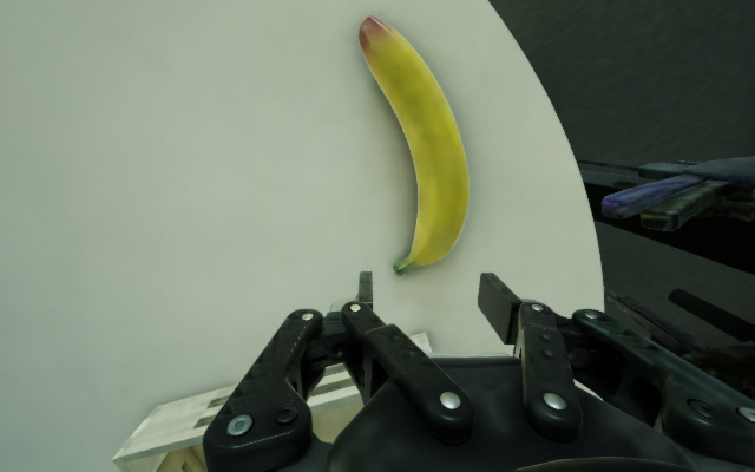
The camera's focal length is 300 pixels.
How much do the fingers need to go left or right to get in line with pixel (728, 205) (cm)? Right 27.7 cm
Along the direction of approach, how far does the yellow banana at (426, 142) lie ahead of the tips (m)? 0.045 m
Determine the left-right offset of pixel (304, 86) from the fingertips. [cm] Left 7.8 cm
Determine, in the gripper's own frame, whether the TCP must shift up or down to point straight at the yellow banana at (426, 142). Up
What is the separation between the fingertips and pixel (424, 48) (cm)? 16.5 cm
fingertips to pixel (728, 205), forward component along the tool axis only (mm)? 86 mm
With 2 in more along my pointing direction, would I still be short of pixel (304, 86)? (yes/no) Yes
